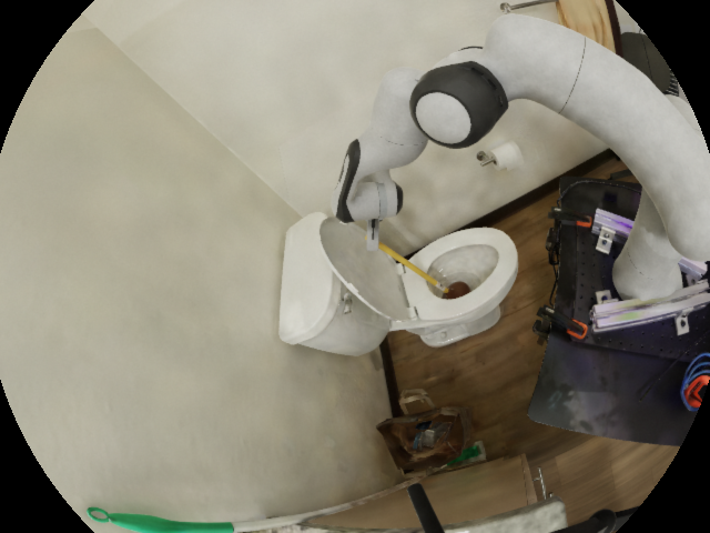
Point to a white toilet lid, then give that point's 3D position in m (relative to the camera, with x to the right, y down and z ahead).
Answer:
(358, 267), at (0.012, 0.002, 0.794)

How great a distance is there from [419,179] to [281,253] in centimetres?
70.5

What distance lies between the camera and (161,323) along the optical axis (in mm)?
412

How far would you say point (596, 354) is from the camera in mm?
299

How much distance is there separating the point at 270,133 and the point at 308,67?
30.1cm

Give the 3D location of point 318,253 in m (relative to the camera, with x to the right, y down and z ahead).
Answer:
(-0.109, -0.038, 0.768)

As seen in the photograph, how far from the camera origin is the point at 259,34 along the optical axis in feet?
1.873

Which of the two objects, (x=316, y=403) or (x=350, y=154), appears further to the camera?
(x=316, y=403)

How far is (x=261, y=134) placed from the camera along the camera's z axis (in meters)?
0.867

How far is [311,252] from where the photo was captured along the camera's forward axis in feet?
2.603

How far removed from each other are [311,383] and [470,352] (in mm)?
797

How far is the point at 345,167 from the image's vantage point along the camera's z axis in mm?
493

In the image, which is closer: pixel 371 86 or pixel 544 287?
pixel 371 86

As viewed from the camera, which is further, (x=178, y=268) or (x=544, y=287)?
(x=544, y=287)

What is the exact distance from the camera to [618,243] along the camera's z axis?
0.337 meters

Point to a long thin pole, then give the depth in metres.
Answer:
(229,525), 0.227 metres

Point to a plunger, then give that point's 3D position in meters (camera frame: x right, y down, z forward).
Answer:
(457, 292), at (0.424, 0.108, 1.000)

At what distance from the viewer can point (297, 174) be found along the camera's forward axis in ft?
3.384

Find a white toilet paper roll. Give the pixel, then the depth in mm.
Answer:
[503,152], 927 mm

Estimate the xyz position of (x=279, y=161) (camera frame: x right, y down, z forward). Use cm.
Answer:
(-31.4, -43.3, 96.9)

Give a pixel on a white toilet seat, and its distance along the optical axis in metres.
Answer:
(422, 260), 1.016 metres

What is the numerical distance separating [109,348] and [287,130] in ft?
2.975
